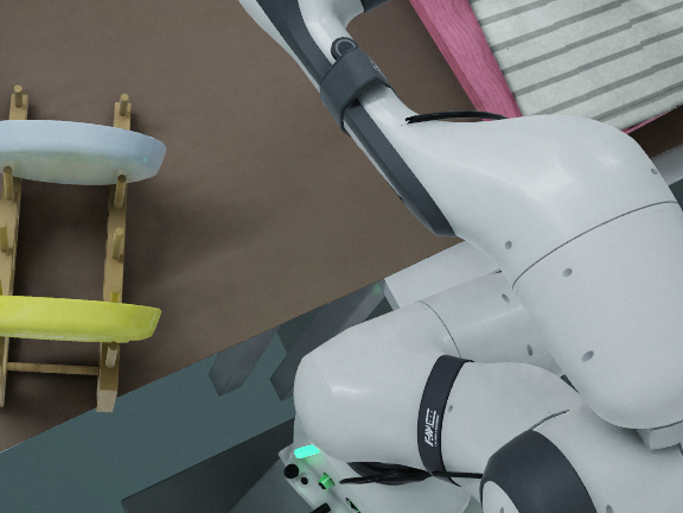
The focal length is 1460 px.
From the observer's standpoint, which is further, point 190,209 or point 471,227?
point 190,209

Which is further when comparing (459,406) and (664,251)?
(459,406)

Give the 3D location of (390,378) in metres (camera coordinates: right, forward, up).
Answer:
(0.038, 1.145, -0.095)

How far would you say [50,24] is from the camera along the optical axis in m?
1.504

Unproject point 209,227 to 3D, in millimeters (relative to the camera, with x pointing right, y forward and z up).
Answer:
(-134, 1476, 29)

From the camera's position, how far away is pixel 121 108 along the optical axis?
1.444 meters

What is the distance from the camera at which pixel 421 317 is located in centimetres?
119.5

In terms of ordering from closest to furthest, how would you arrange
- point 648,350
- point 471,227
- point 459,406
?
point 648,350, point 471,227, point 459,406

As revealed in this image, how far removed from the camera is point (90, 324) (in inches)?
46.30

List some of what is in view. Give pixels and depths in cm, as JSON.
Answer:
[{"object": "yellow plate", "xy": [45, 314], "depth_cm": 116.3}, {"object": "wooden dish rack", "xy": [106, 388], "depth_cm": 130.0}, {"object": "light blue plate", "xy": [55, 157], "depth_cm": 127.4}]

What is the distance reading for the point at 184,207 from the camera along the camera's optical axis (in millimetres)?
1477

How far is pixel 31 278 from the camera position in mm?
1427

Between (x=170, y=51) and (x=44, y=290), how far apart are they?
287 mm

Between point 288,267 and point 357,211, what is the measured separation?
9.6cm

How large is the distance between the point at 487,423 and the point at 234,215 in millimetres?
496

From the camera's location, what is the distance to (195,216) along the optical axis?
147.6 centimetres

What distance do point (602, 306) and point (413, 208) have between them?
5.36 inches

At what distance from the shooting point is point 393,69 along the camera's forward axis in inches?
61.56
